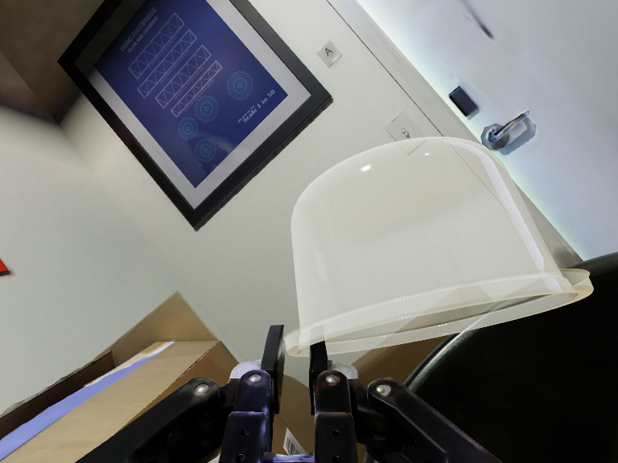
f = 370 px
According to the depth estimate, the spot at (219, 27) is 1211 mm from the camera.
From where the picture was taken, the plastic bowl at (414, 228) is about 139 mm away.
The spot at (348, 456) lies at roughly 103 mm from the camera.
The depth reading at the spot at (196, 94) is 1252 mm.
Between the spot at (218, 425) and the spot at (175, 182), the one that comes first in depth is the spot at (218, 425).
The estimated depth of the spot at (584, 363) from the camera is 286 mm.
